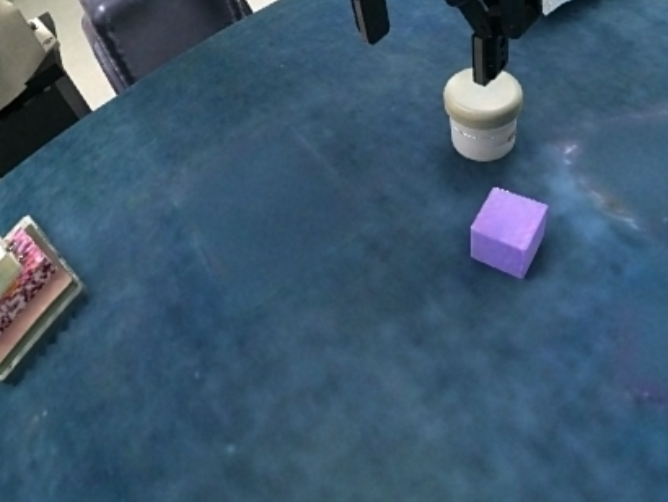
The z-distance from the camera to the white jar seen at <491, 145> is 361 millimetres.
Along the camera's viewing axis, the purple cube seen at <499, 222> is 306 millimetres out.
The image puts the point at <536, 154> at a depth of 370 millimetres.
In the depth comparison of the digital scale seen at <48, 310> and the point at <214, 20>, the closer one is the digital scale seen at <48, 310>.
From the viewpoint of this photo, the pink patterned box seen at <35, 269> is 373 millimetres away.
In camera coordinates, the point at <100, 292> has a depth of 392 millimetres.
